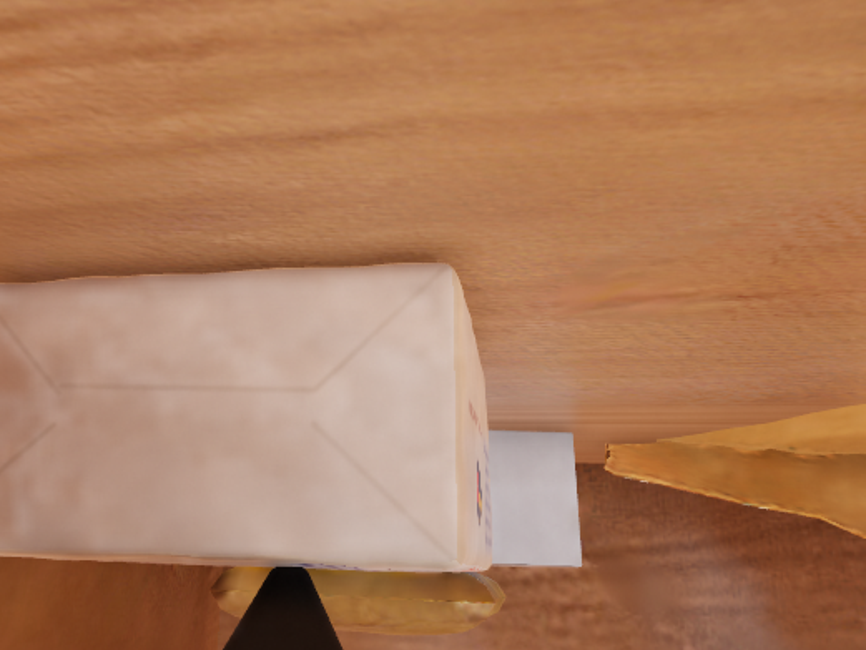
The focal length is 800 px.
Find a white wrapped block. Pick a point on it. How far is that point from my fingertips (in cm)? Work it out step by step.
Where the fingertips would meet: pixel (289, 601), depth ≈ 11.0 cm
White wrapped block: pixel (215, 459), depth ≈ 9.8 cm
Forward = object depth − fingertip depth = 9.8 − 11.0 = -1.2 cm
Right of the fingertips ≈ -0.8 cm
Down from the fingertips ≈ -2.3 cm
Total distance = √(forward² + right² + down²) = √((-1.2)² + (-0.8)² + (-2.3)²) = 2.7 cm
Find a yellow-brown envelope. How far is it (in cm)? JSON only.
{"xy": [810, 462], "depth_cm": 21.0}
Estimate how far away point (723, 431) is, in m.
0.214
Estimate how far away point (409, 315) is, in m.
0.100
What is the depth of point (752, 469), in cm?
21.9
